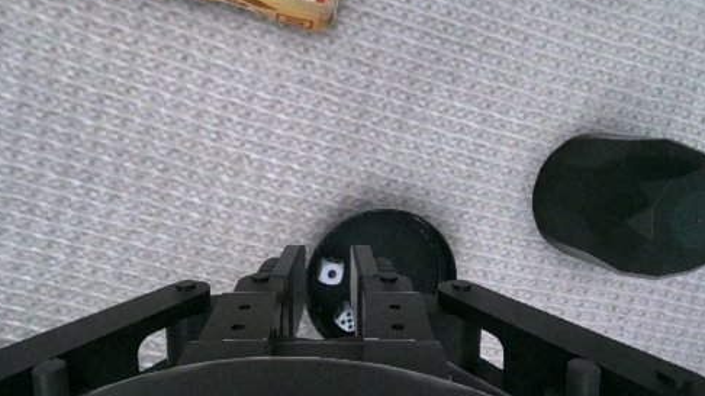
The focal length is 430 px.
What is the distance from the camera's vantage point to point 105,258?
21.4 cm

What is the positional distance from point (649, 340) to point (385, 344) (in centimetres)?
29.5

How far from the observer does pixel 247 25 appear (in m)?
0.208

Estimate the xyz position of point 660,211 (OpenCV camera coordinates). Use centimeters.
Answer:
(13.3, 0.6, 19.2)

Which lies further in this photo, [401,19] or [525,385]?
[401,19]

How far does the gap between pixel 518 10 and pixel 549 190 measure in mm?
98

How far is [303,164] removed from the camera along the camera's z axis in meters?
0.225

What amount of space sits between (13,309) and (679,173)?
31.7 centimetres

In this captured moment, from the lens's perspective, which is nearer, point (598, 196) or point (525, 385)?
point (525, 385)

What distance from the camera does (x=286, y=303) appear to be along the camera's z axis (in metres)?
0.123

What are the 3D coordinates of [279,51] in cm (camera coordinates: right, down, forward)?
(-3.7, -7.3, 21.3)

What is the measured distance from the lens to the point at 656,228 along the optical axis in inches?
7.59

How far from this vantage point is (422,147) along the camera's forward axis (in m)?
0.236

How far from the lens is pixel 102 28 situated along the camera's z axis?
19.6 centimetres

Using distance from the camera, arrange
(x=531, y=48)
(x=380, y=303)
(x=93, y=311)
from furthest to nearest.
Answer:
(x=531, y=48), (x=93, y=311), (x=380, y=303)

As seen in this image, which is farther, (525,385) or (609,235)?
(609,235)

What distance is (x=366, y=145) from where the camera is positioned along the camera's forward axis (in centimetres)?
23.0

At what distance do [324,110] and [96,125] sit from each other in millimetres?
111

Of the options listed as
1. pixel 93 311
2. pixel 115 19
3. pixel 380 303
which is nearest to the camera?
pixel 380 303

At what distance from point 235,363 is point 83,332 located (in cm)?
7.6

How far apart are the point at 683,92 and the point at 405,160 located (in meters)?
0.173

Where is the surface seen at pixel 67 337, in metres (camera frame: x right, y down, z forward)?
(-0.056, 0.027, 0.084)

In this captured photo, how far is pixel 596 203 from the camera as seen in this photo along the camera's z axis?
20.7 cm
